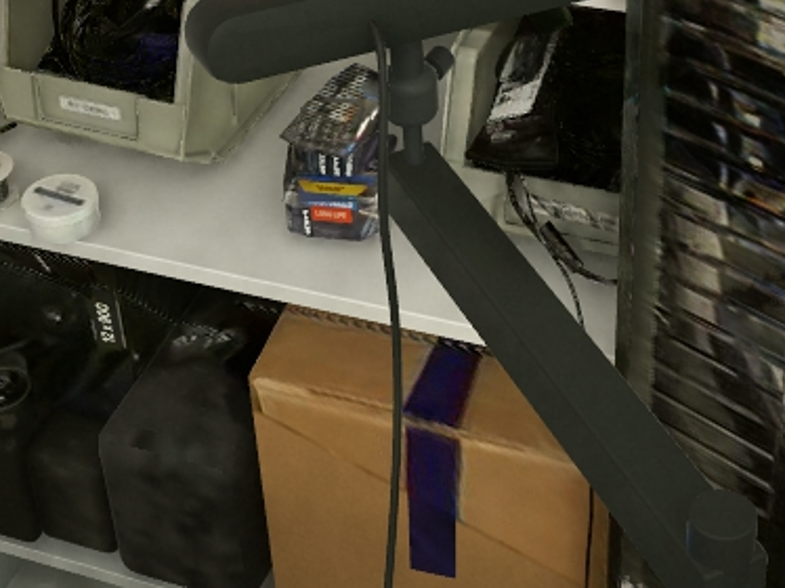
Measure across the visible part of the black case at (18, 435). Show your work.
Physical span ≈ 18.0 cm
Endpoints: (13, 367), (28, 541)
Span in pixels = sqrt((28 - 13)^2 + (541 - 367)^2) = 175 px
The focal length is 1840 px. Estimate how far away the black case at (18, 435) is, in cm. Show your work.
Depth = focal length * physical span / span in pixels = 1840 * 18.0 / 175 = 189.3 cm
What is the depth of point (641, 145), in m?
1.218
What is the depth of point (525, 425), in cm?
149.0
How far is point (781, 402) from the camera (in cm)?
123.7
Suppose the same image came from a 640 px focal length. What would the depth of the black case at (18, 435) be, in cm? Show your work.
Depth = focal length * physical span / span in pixels = 640 * 18.0 / 175 = 65.8 cm
